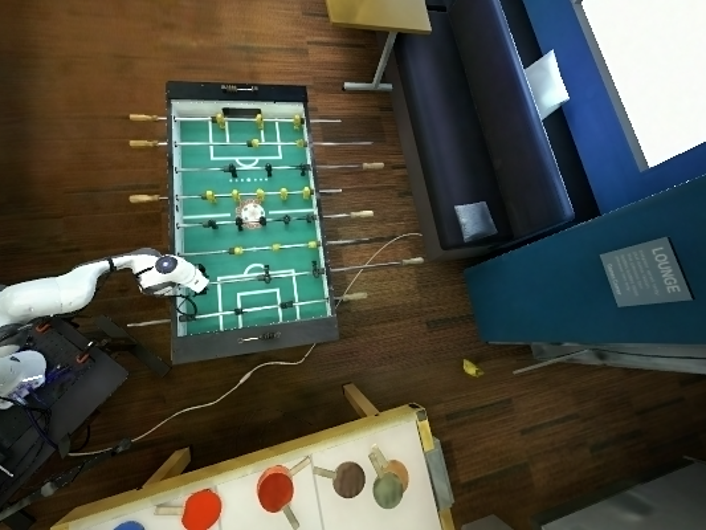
Prompt: what depth is the table tennis paddle at (199, 505) at
Give it in feet.
Response: 4.1

Prompt: depth from camera for point (162, 383)
Give it in feet.
Response: 6.5

Prompt: Could you estimate how far the foosball rod at (297, 118) is from the camera in feet?
Response: 5.5

